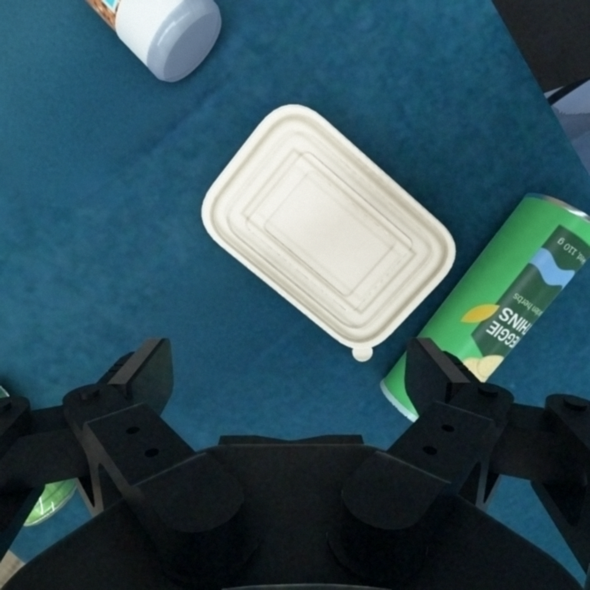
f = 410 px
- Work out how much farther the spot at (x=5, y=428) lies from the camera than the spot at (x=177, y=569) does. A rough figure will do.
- Roughly 0.03 m
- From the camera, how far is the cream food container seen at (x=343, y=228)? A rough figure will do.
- Roughly 0.32 m
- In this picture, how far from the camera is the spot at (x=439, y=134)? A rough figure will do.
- Roughly 0.34 m
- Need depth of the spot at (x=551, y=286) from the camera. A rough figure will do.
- Roughly 0.31 m
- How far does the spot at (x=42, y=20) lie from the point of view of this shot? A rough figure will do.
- Roughly 0.32 m
